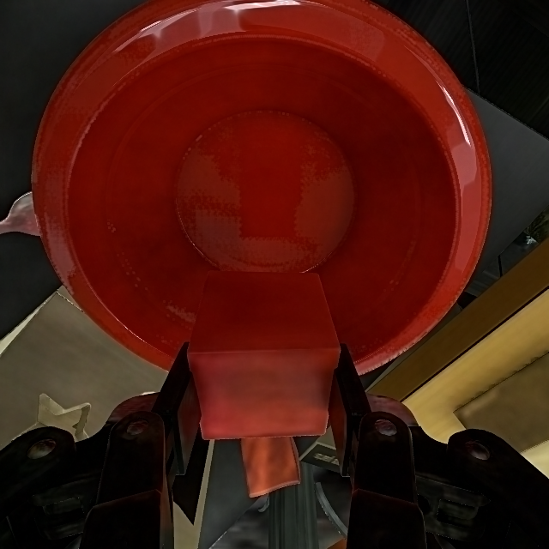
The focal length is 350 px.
> At what distance from the camera does the red block near (x=244, y=344) appear? In inches, please.
4.1
> From the camera's viewpoint, is point (x=163, y=129) closer in than point (x=192, y=23)? (Y/N)
N
> Please determine how far apart the red block near (x=244, y=344) and point (x=192, y=23) are. In inches, please.
3.6
